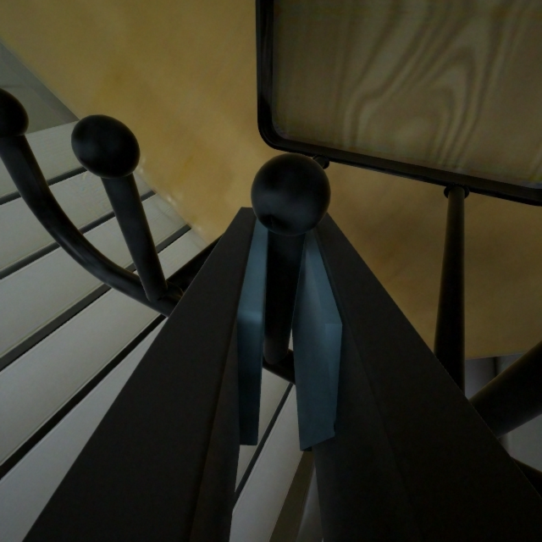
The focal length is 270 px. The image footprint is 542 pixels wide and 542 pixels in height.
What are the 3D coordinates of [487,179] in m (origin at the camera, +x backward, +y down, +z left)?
(-0.167, -0.058, -0.136)

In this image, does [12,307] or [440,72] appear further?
[12,307]

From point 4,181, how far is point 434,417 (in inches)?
18.91

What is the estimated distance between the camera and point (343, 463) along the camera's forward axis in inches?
1.13

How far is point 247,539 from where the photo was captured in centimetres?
33.5

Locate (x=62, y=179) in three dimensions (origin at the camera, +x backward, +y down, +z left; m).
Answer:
(-0.385, -0.132, 0.302)

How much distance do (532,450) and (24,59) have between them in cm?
80.3

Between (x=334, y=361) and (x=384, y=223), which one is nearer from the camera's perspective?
(x=334, y=361)

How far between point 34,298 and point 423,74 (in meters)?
0.412

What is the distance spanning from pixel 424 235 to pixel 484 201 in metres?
0.056

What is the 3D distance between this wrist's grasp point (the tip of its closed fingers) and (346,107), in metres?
0.163

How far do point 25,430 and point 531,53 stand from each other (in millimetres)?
474

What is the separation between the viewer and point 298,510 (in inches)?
19.21

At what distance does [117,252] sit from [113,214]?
0.243ft

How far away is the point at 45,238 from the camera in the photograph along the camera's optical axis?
1.091 ft

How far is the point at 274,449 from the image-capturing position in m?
0.396

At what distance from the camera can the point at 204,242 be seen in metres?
0.456

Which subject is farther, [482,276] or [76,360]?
[76,360]

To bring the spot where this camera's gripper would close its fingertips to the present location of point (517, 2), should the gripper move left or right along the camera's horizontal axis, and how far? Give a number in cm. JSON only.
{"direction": "right", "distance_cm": 11.1}

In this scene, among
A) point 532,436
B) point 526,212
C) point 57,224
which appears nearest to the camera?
point 57,224

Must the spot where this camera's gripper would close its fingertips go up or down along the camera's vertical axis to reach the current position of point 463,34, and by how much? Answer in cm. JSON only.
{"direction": "up", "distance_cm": 11.9}

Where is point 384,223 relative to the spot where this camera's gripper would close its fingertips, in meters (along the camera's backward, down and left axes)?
(-0.212, -0.049, -0.119)

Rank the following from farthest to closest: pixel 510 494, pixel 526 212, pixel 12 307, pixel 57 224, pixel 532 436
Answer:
pixel 12 307 > pixel 532 436 > pixel 526 212 > pixel 57 224 > pixel 510 494

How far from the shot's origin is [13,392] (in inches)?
10.55

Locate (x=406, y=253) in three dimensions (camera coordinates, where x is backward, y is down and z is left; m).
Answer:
(-0.292, -0.019, -0.148)

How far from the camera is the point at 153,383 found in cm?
2.1

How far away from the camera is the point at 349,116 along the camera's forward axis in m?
0.183
